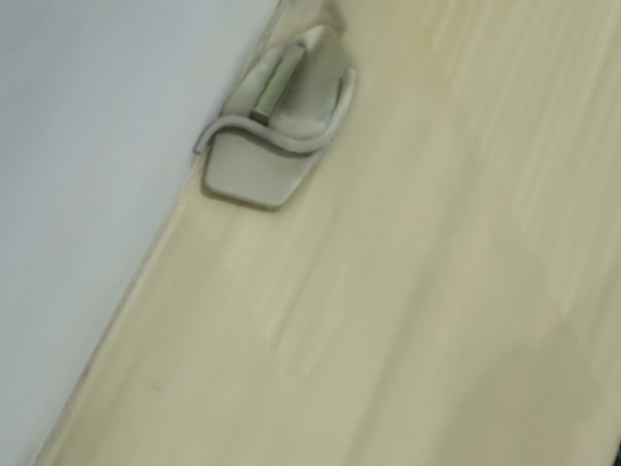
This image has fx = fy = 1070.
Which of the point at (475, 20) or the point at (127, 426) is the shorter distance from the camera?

point at (127, 426)

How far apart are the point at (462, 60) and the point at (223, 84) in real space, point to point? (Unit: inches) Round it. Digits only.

10

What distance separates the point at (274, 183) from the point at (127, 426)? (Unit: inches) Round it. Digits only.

10

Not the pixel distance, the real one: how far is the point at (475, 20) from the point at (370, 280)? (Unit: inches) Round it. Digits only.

12

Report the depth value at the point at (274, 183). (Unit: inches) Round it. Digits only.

39

